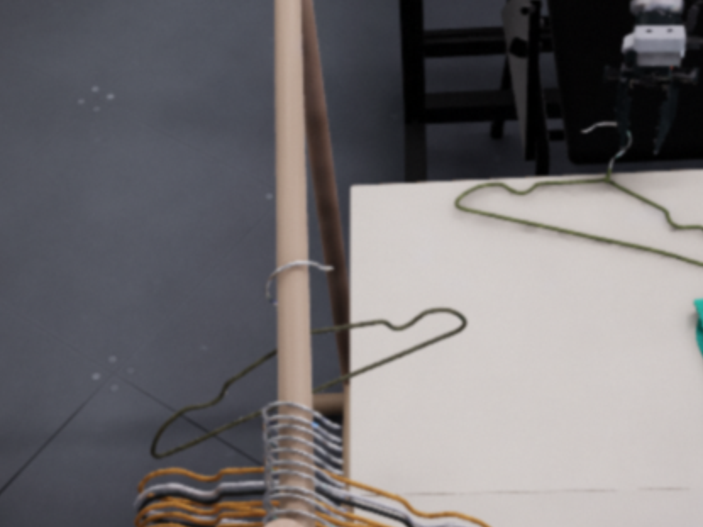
Operator: Which is further into the scene, point 551,295 or the wooden clothes rack located at 295,72?
Robot: Point 551,295 is further away.
Operator: Depth estimate for point 119,175, please. (in m) No need to be exact.
Robot: Roughly 2.6 meters from the viewpoint.
Operator: Determine the distance from point 44,214 to the wooden clothes rack located at 295,72. (in m) No need to be exact.
Robot: It comes to 1.5 meters.
Operator: Depth of point 541,339 from the viewer in m? No need to be exact.
Robot: Point 541,339 sits about 1.3 meters away.
Operator: How far would I have to move to get from point 119,175 to point 375,470 in a straight line in m? No need to be exact.
Robot: I get 1.5 meters.
